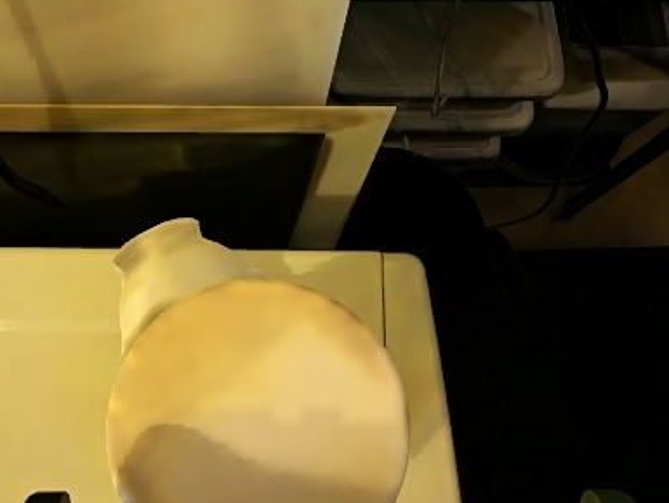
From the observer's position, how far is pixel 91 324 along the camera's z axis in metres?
0.35

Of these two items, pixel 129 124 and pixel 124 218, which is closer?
pixel 129 124

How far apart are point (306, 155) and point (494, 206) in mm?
1050

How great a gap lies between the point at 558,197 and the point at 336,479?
58.10 inches

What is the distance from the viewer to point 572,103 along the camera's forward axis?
1.10 meters

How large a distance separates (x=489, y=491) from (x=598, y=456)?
233 mm

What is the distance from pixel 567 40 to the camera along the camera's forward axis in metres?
1.05

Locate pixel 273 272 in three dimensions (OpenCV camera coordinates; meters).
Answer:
(-0.034, 0.012, 0.366)

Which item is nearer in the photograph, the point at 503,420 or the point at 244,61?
the point at 244,61

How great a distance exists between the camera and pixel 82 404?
0.34 meters

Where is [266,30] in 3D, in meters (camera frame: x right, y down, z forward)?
(-0.037, -0.118, 0.360)

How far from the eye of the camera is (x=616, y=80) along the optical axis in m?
1.04

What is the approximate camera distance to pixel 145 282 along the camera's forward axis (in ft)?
0.66

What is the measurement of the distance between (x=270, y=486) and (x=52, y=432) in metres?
0.25

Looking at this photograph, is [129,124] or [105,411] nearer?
[105,411]

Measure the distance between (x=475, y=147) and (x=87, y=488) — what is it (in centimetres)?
95.5

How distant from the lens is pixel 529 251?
4.803ft

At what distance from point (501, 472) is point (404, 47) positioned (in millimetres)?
843

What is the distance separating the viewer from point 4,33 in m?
0.34

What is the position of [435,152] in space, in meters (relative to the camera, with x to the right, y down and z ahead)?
(0.164, -0.164, 1.137)

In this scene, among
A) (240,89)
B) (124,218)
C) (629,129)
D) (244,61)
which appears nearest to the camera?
(244,61)

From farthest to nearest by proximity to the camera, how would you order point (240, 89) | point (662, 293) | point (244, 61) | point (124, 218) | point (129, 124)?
1. point (662, 293)
2. point (124, 218)
3. point (129, 124)
4. point (240, 89)
5. point (244, 61)

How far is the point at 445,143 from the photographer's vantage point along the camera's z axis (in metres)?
1.12
